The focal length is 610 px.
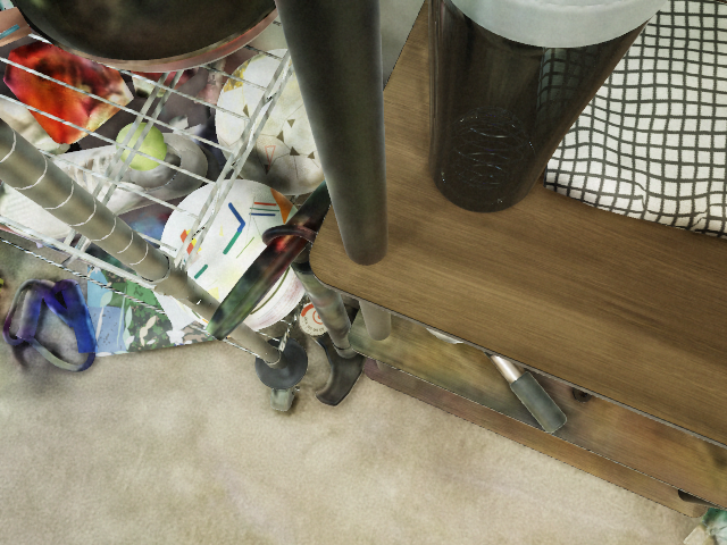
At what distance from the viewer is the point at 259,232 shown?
29.54 inches

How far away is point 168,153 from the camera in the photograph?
2.956 ft

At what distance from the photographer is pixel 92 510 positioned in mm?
1040

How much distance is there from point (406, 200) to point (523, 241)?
81 mm

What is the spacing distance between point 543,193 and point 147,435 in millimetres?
898

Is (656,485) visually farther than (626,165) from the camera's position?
Yes

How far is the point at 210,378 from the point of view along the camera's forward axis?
1098 millimetres

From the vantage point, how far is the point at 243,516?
103.1cm

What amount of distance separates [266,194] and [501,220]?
0.45 metres

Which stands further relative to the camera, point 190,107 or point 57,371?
point 57,371

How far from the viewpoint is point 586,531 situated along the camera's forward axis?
3.319ft

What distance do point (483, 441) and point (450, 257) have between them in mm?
740

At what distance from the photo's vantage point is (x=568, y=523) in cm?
101.6

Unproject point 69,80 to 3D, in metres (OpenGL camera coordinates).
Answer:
(-0.424, 0.278, -0.885)

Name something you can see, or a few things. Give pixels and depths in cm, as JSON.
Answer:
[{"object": "dark grey cylindrical handle", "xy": [527, 388], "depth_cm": 68.6}, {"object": "tumbler", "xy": [481, 170], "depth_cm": 33.6}]

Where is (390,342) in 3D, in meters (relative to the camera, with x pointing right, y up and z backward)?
(0.032, -0.084, -0.737)

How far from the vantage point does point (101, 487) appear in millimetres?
1050

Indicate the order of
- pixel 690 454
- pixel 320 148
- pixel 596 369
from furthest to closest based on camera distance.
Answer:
pixel 690 454 > pixel 596 369 > pixel 320 148
